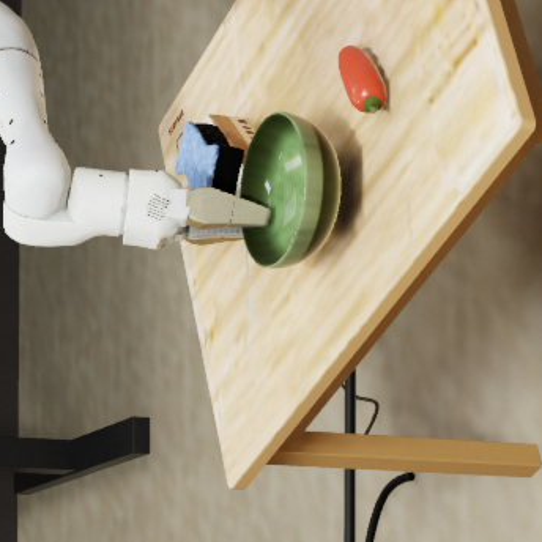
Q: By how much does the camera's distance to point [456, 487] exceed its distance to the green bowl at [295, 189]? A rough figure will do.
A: 60 cm
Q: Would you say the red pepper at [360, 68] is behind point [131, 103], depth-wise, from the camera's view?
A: No
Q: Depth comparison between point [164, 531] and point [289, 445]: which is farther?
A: Point [164, 531]
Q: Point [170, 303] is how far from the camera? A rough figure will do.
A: 460 cm
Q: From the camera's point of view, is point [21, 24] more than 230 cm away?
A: Yes
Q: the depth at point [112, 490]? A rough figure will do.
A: 478 cm
